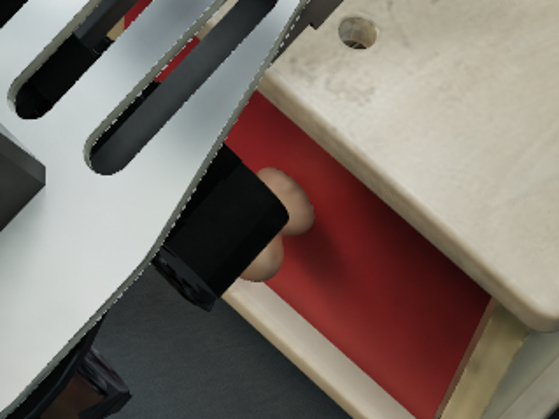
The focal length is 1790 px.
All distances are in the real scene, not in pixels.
I want to know how far pixel <46, 335> is from pixel <200, 412>. Tell me briefly. About 20.2 centimeters.
Pixel <346, 163> from pixel <79, 202>, distance? Tell me briefly. It comes to 12.4 centimeters.
Give the depth of pixel <46, 335> relative to the camera. Tell me briefly. Looks like 26.2 centimeters.
Need depth of pixel <79, 202> from the camera. Tell me briefly. 26.6 centimeters.
